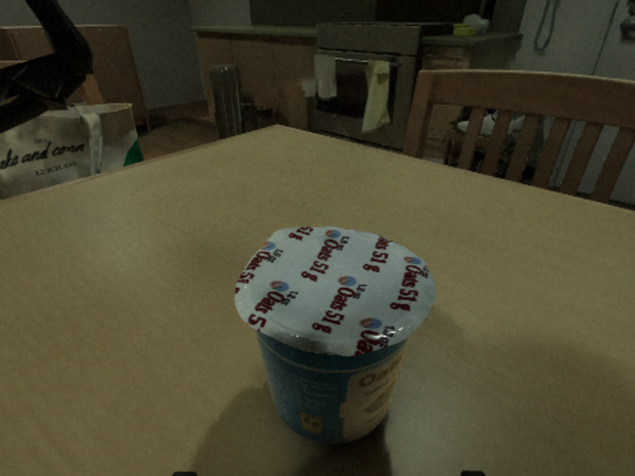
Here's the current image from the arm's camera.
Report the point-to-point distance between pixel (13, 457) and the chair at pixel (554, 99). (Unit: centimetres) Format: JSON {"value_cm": 76.8}
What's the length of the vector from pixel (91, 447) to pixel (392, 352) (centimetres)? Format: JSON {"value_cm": 16.8}
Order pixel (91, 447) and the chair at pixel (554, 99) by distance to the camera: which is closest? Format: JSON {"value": "pixel (91, 447)"}
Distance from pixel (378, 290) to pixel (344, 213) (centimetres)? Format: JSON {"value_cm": 24.8}
